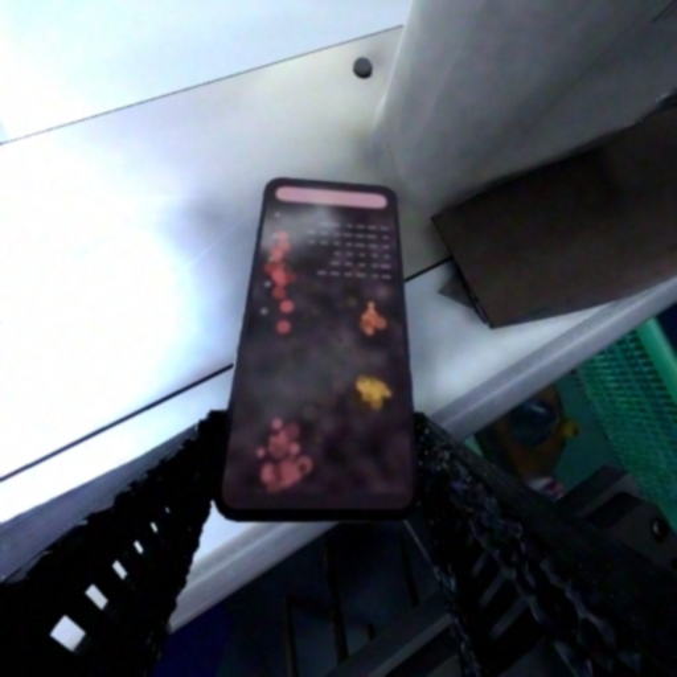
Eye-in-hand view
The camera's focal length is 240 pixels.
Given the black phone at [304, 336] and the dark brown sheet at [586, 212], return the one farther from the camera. dark brown sheet
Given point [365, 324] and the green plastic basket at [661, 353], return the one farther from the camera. green plastic basket at [661, 353]
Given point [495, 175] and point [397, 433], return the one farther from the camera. point [495, 175]
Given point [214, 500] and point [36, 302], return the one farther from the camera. point [36, 302]
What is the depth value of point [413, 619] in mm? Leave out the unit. 126
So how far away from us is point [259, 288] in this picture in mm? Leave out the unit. 110
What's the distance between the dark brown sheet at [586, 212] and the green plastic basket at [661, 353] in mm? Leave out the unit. 486
